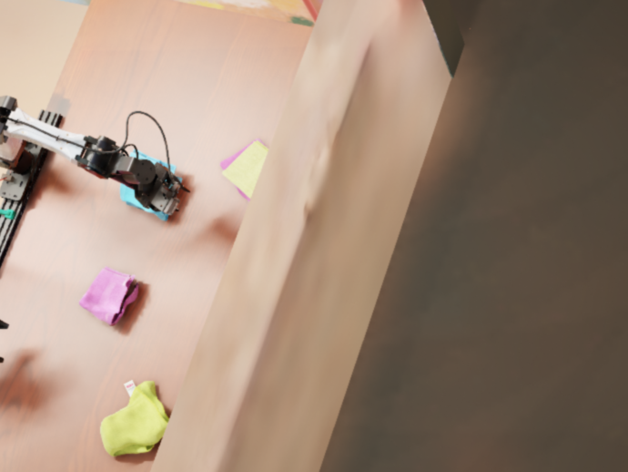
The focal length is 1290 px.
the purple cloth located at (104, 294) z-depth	10 ft
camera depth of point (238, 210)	10 ft
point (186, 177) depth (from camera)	11 ft
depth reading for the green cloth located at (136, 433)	10 ft
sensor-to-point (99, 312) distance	10 ft
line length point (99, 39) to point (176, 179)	2 ft
